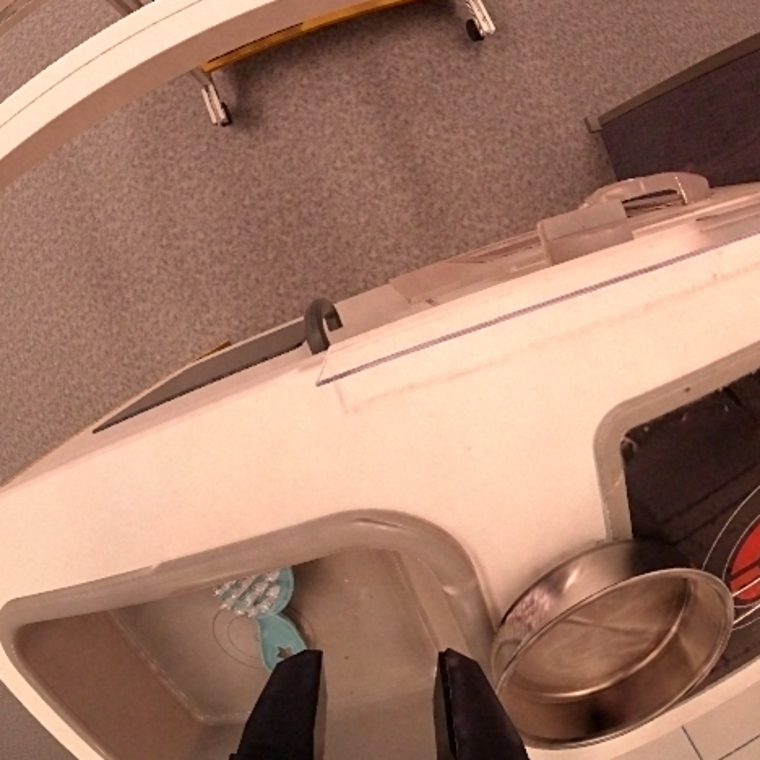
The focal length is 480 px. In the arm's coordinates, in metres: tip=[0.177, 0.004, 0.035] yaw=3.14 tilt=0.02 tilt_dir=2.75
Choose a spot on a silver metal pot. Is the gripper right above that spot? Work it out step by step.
Silver metal pot: at (637, 658)
Going straight down, the gripper lands at: (374, 498)
Error right in the picture: about 0.118 m
Error up in the picture: about -0.057 m
Picture right, in the arm's axes = (cos(yaw), sin(yaw)) = (cos(3.14), sin(3.14)) = (-1.000, 0.002)
Picture up, in the arm's axes = (-sin(yaw), cos(yaw)) = (-0.002, -1.000)
Move = error right * picture right + error up * picture up = 0.118 * (-1.000, 0.002) + (-0.057) * (-0.002, -1.000) = (-0.118, 0.057) m
New position = tip + move = (0.177, 0.004) + (-0.118, 0.057) = (0.059, 0.061) m
Length of the move = sqrt((-0.118)^2 + 0.057^2) = 0.131 m
Lined up (within 0.02 m)? 0.131 >= 0.02, so no
